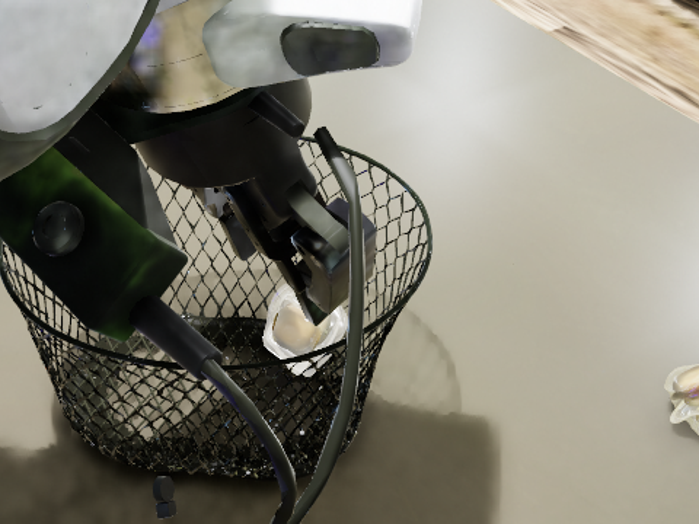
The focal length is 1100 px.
The image puts the surface at (635, 216) at a depth of 73cm.
Between the black basket located at (104, 424) and the surface at (503, 264), the greater distance from the camera belongs to the surface at (503, 264).
Between the surface at (530, 144) and the surface at (16, 233), the object deeper in the scene is the surface at (530, 144).
